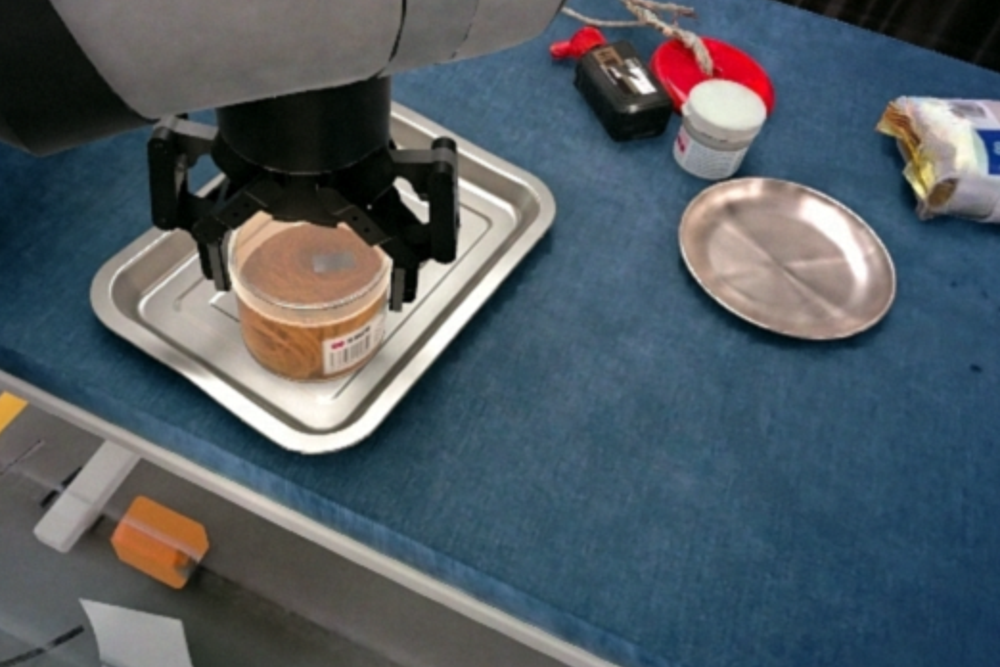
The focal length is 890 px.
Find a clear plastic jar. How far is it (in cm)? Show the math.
Position in the image: (269, 349)
Endpoints: (243, 340), (384, 331)
Span in the image = sqrt((384 - 243)**2 + (340 - 331)**2) = 141 px
Physical span ~ 7.7 cm
Distance from the camera = focal length * physical span / span in the image = 890 * 7.7 / 141 = 48.6 cm
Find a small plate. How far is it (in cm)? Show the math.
Position in the image: (742, 246)
Endpoints: (686, 207), (888, 308)
Span in the image = sqrt((888 - 686)**2 + (308 - 207)**2) = 226 px
Physical span ~ 13.9 cm
Distance from the camera = focal length * physical span / span in the image = 890 * 13.9 / 226 = 54.7 cm
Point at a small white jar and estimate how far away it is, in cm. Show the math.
Position in the image: (723, 161)
Endpoints: (674, 142), (741, 161)
Span in the image = sqrt((741 - 674)**2 + (161 - 142)**2) = 70 px
Physical span ~ 4.7 cm
Distance from the camera = focal length * physical span / span in the image = 890 * 4.7 / 70 = 59.8 cm
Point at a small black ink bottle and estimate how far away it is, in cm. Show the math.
Position in the image: (629, 114)
Endpoints: (590, 49), (656, 137)
Span in the image = sqrt((656 - 590)**2 + (137 - 49)**2) = 110 px
Physical span ~ 8.1 cm
Distance from the camera = focal length * physical span / span in the image = 890 * 8.1 / 110 = 65.5 cm
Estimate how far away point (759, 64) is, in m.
0.713
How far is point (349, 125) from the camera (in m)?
0.354
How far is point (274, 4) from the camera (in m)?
0.188
